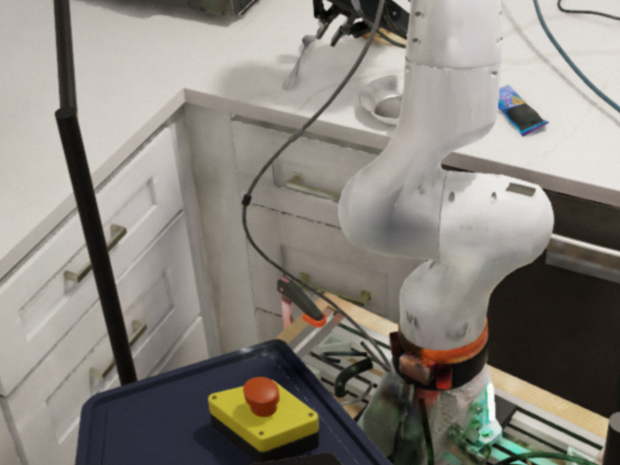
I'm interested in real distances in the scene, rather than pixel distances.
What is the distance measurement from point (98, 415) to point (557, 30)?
3.751 feet

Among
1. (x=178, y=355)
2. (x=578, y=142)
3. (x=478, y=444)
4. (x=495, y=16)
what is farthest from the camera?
(x=178, y=355)

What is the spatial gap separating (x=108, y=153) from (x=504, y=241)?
788mm

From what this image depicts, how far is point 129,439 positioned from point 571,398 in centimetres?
95.8

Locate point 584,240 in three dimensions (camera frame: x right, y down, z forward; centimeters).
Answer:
(43.5, 1.3, 180.1)

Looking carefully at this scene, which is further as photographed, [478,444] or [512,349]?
[512,349]

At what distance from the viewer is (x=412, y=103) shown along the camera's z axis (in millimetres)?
1293

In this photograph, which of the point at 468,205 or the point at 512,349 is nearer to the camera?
the point at 468,205

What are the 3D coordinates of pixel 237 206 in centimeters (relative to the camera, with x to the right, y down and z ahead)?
(-13.8, -5.0, 216.8)

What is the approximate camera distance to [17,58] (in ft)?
6.937

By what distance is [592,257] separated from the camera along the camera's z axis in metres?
1.750

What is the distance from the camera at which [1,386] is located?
175.9 centimetres

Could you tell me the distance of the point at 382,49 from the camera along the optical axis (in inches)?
80.90

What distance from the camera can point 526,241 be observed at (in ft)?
4.300

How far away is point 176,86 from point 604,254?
79.2 cm

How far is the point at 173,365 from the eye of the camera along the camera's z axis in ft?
7.349

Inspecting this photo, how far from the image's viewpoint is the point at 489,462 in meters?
1.540

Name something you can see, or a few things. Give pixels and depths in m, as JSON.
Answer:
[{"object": "drawer", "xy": [51, 303], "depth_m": 1.839}, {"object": "snack packet", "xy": [508, 104], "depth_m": 1.868}]
